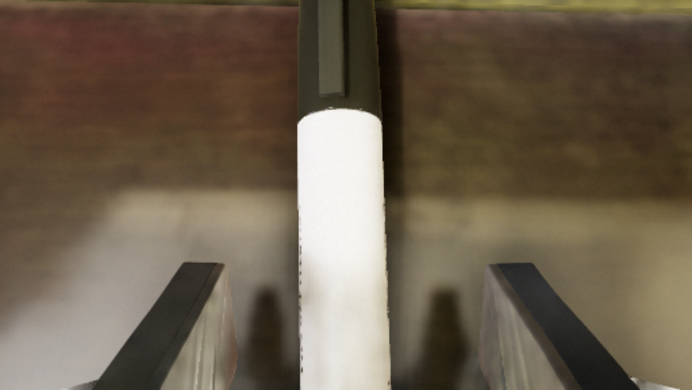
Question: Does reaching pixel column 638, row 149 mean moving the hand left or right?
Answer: right

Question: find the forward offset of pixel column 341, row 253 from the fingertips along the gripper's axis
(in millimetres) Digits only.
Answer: 6

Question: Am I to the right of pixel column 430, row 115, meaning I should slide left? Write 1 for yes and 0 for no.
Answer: 0

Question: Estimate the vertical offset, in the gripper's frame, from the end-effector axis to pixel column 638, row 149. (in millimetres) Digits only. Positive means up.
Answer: 19

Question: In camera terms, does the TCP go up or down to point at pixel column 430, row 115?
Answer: up

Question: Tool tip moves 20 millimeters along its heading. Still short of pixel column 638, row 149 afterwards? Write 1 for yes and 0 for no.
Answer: 1

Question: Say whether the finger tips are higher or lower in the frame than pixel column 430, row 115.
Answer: lower

